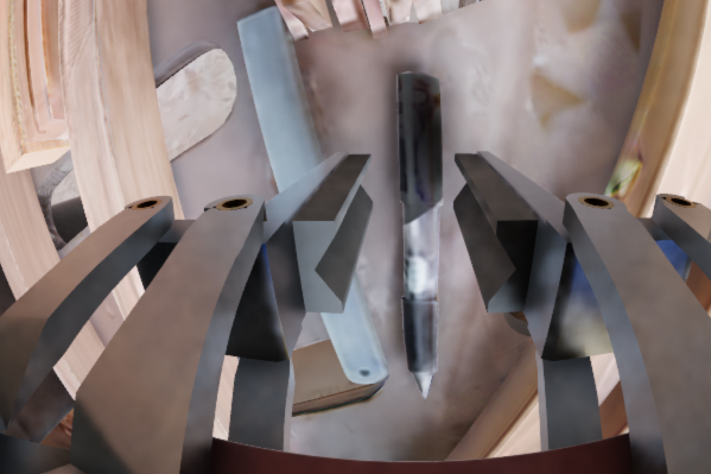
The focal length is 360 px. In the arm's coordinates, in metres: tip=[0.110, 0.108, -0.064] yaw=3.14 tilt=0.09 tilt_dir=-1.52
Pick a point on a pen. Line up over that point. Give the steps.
Pen: pixel (420, 98)
Going straight down, the gripper lands at: (413, 179)
Error right in the image ≈ 0.003 m
Error up in the image ≈ 0.029 m
Image right, in the arm's axes = (cos(yaw), sin(yaw)) = (cos(3.14), sin(3.14)) = (-1.000, 0.002)
Image up, in the arm's axes = (-sin(yaw), cos(yaw)) = (-0.002, -1.000)
Move = error right · image right + error up · image up = 0.003 · (-1.000, 0.002) + 0.029 · (-0.002, -1.000) = (-0.003, -0.029) m
Goal = tip + move = (0.110, 0.108) + (-0.003, -0.029) = (0.107, 0.079) m
Length of the move = √((-0.003)² + (-0.029)²) = 0.029 m
Lined up before moving (within 0.02 m)? 0.029 ≥ 0.02, so no
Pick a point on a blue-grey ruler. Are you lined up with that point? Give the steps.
Blue-grey ruler: pixel (279, 100)
Going straight down, the gripper lands at: (413, 179)
Error right in the image ≈ -0.051 m
Error up in the image ≈ 0.031 m
Image right, in the arm's axes = (cos(yaw), sin(yaw)) = (cos(3.14), sin(3.14)) = (-1.000, 0.002)
Image up, in the arm's axes = (-sin(yaw), cos(yaw)) = (-0.002, -1.000)
Move = error right · image right + error up · image up = -0.051 · (-1.000, 0.002) + 0.031 · (-0.002, -1.000) = (0.051, -0.031) m
Goal = tip + move = (0.110, 0.108) + (0.051, -0.031) = (0.161, 0.077) m
Length of the move = √(0.051² + (-0.031)²) = 0.060 m
Lined up (within 0.02 m)? 0.060 ≥ 0.02, so no
